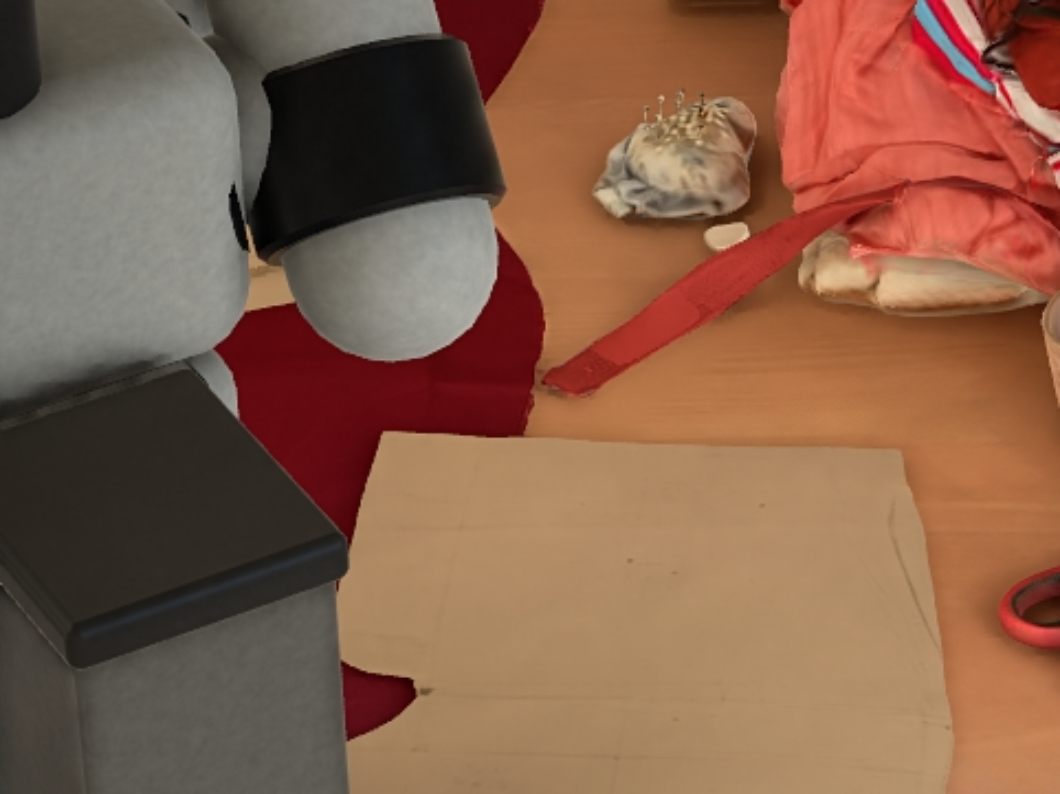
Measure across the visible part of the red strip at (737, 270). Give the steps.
Physical size: about 16.6 cm
Edge pixels: (556, 390), (852, 195)
Apparent size = sqrt((852 - 556)^2 + (390 - 195)^2) = 354 px
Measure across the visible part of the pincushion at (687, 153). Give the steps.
Physical size: about 7.0 cm
Edge pixels: (606, 153), (749, 153)
Apparent size = 749 - 606 = 143 px
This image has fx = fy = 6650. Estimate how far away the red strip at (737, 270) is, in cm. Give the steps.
Depth = focal length * physical size / apparent size = 6650 * 16.6 / 354 = 311.8 cm
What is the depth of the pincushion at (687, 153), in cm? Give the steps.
Depth = focal length * physical size / apparent size = 6650 * 7.0 / 143 = 325.5 cm
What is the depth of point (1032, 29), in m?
3.09
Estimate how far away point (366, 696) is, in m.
2.88
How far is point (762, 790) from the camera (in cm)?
282.1
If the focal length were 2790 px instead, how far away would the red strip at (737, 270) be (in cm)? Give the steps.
Depth = focal length * physical size / apparent size = 2790 * 16.6 / 354 = 130.8 cm
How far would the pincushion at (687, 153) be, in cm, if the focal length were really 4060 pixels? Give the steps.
Depth = focal length * physical size / apparent size = 4060 * 7.0 / 143 = 198.7 cm
